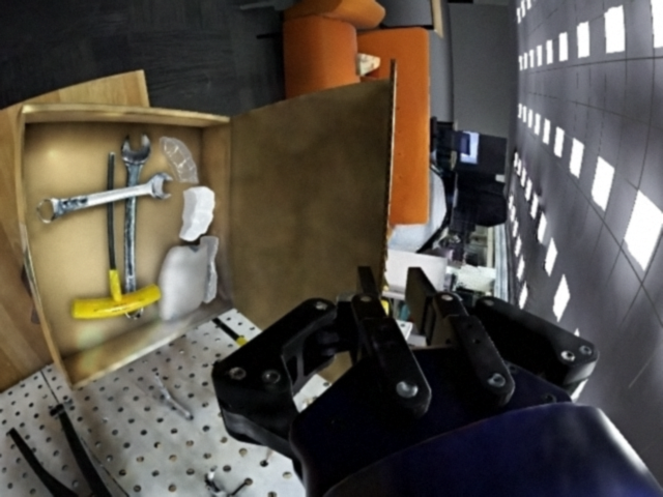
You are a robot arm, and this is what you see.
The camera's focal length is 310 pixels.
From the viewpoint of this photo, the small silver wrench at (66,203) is 0.197 metres away.
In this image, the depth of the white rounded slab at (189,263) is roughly 0.338 metres.
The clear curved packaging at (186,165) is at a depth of 0.323 metres.
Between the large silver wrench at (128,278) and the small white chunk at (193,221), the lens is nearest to the large silver wrench.
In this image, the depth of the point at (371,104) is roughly 0.177 metres.
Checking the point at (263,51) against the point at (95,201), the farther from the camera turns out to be the point at (263,51).
